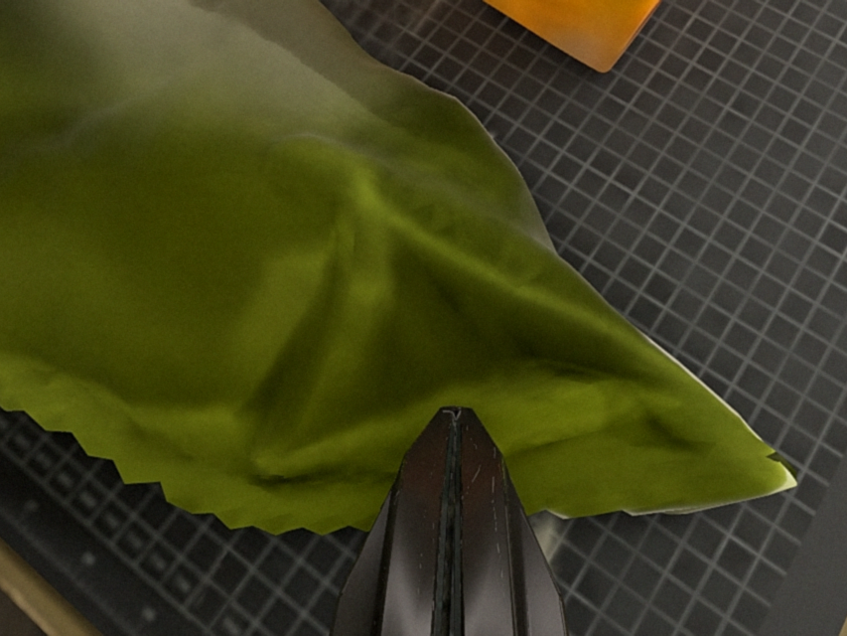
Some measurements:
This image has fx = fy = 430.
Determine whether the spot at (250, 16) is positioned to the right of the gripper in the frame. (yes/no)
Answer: No.
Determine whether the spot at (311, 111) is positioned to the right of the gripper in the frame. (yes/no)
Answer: No.
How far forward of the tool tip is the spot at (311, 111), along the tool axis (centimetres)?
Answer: 8.4cm.
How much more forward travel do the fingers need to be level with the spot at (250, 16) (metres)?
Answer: 0.121m.
